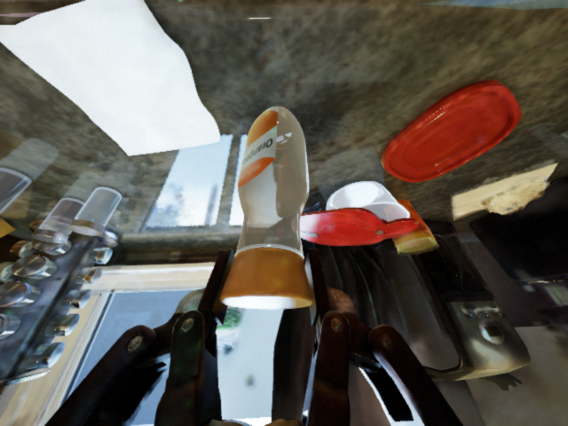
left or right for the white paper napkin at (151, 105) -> That's left.
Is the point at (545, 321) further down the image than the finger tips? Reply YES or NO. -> YES.
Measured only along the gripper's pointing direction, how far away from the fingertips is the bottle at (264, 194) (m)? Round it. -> I'd say 0.02 m.
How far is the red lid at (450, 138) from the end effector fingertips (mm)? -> About 345 mm straight-line.
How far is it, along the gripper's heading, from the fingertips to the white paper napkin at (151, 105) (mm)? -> 178 mm in the pointing direction.
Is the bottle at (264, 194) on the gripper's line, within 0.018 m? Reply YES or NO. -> NO
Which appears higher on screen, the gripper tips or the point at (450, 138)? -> In the picture, the point at (450, 138) appears higher than the gripper tips.
